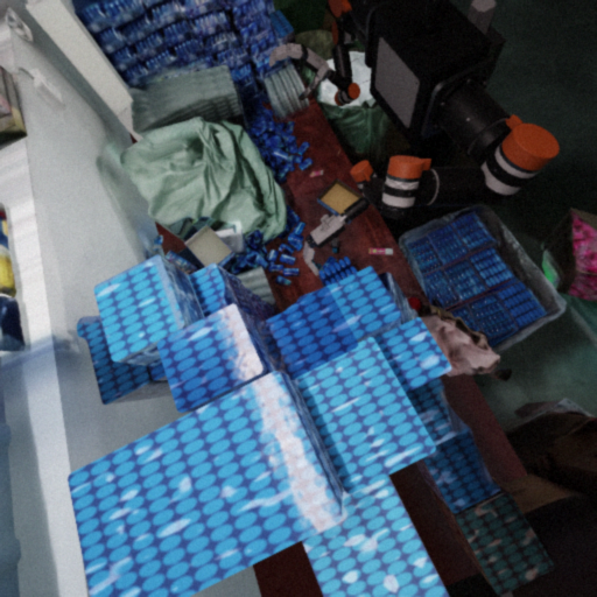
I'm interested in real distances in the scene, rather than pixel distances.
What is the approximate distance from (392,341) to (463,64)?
31.79 inches

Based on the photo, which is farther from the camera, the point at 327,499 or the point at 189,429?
the point at 189,429

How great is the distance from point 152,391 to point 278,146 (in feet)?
3.824

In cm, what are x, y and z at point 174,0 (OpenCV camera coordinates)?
(-47.3, -113.4, 121.0)

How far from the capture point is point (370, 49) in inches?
42.75

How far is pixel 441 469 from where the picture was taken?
0.825 metres

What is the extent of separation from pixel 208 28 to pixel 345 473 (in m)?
1.653

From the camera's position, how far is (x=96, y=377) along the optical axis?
70.2 centimetres

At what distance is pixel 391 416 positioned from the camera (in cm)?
57.5

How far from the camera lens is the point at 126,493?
1.669 ft

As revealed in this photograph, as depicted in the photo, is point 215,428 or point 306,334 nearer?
point 215,428

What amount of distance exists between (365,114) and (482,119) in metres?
1.021

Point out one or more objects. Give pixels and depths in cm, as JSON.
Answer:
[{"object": "blue patterned pack", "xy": [147, 303], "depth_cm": 60.1}, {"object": "pale green cloth", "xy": [176, 176], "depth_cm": 117.1}]

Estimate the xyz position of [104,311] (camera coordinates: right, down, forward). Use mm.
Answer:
(-372, 26, 610)

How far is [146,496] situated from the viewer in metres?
0.503

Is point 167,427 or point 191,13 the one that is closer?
point 167,427

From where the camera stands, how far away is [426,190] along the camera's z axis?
0.843 metres

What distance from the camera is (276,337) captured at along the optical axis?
64.7cm
